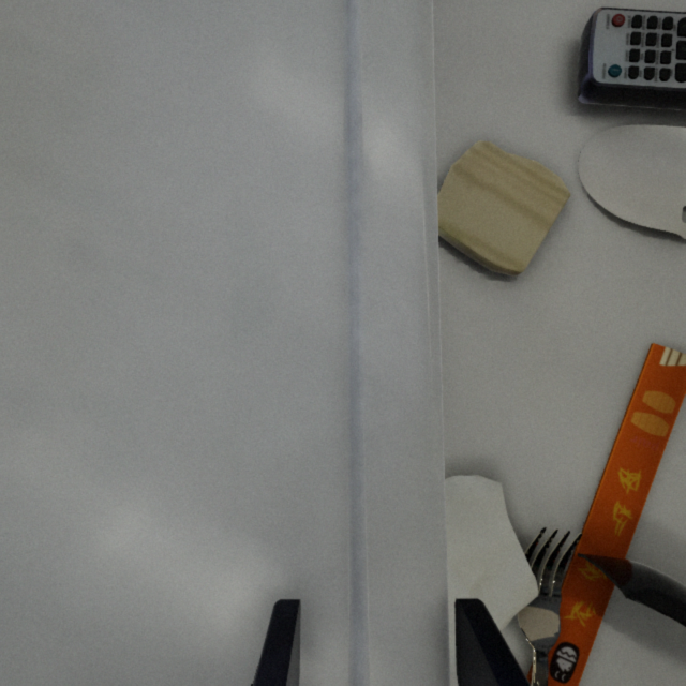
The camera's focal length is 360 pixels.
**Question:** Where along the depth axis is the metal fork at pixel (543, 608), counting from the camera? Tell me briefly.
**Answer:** It's 201 millimeters away.

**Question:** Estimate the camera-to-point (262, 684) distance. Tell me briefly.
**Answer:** 64 millimeters or so.

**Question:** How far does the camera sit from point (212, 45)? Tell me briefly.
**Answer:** I'd estimate 104 millimeters.

